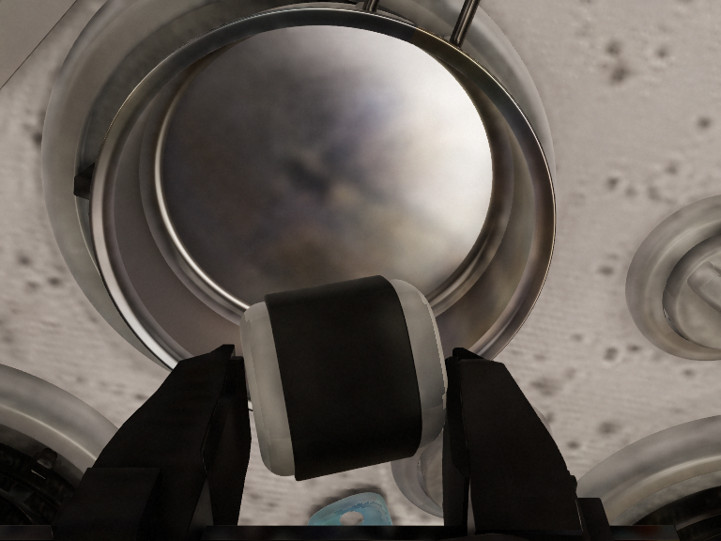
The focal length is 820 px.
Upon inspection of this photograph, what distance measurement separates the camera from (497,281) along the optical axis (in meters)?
0.20

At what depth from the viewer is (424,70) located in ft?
0.60

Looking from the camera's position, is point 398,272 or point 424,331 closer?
point 424,331

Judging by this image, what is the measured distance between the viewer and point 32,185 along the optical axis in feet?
0.73

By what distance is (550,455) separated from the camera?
0.398 feet

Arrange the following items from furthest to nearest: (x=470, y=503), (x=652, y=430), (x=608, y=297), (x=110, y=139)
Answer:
1. (x=652, y=430)
2. (x=608, y=297)
3. (x=110, y=139)
4. (x=470, y=503)

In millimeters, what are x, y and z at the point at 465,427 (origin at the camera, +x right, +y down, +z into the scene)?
(16, 25, 128)

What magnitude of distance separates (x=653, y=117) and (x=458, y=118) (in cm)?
5.7

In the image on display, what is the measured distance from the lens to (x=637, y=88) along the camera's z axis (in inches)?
8.12

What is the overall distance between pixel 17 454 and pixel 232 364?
0.453ft

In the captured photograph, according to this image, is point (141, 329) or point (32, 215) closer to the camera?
point (141, 329)

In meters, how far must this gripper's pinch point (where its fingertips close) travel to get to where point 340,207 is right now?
0.06

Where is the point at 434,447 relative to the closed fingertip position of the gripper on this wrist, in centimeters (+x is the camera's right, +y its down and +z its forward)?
(2.6, 3.0, 9.5)

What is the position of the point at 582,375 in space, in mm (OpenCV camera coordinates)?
(69, 32, 252)

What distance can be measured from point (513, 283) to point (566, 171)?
4.7 cm

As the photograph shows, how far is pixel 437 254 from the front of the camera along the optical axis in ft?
0.68

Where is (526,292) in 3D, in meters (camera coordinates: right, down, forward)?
(0.037, 0.005, 0.181)

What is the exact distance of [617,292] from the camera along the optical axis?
0.24m

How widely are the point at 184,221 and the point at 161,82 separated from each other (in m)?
0.05

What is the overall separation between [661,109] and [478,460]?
12.8cm

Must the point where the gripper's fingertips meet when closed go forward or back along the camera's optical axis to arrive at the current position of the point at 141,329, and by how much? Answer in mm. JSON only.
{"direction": "forward", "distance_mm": 27}

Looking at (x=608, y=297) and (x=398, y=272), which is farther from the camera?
(x=608, y=297)

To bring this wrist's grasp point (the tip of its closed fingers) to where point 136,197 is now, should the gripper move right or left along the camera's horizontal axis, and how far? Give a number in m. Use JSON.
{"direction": "left", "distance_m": 0.049}

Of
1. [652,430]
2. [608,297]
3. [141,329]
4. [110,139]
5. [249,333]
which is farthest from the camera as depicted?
[652,430]

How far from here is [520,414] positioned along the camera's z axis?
0.13m

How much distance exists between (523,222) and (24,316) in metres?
0.15

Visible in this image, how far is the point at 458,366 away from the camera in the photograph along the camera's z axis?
0.14 m
